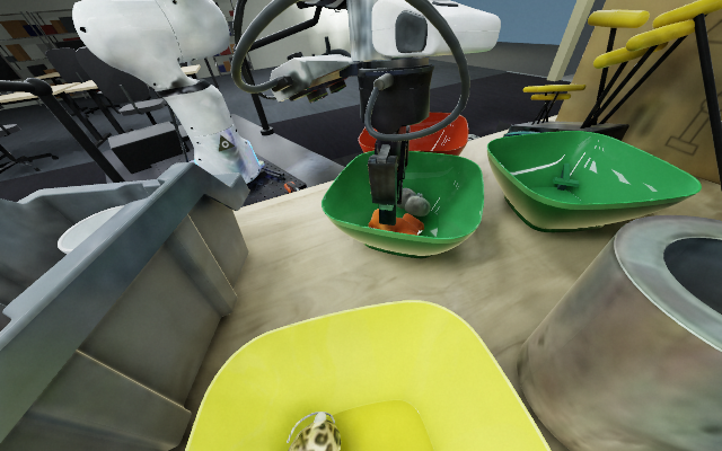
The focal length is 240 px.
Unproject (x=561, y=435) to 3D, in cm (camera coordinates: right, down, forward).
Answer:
(15.1, 15.9, 18.3)

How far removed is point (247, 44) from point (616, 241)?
0.220m

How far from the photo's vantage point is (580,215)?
0.284 m

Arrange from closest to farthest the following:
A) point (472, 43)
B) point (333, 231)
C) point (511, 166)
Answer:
point (472, 43), point (333, 231), point (511, 166)

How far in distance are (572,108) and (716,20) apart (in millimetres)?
207

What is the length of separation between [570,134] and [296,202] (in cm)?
49.1

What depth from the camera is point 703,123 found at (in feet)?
1.290

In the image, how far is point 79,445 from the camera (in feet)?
0.464

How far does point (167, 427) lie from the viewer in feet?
0.628

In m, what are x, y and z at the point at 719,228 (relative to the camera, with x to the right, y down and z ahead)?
(0.199, 0.002, 0.135)

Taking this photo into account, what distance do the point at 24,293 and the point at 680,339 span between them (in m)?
0.301

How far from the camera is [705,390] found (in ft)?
0.329

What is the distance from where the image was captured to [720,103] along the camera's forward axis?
1.223ft

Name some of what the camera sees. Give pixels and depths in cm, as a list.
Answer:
- green container [631,173]: 34.7 cm
- plush leopard [323,436]: 16.7 cm
- yellow rod [609,58]: 34.9 cm

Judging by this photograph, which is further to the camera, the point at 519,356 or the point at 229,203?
the point at 229,203

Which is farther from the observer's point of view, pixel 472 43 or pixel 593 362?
pixel 472 43

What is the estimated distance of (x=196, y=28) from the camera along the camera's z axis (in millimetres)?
481

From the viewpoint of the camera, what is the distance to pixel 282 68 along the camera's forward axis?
20.1cm
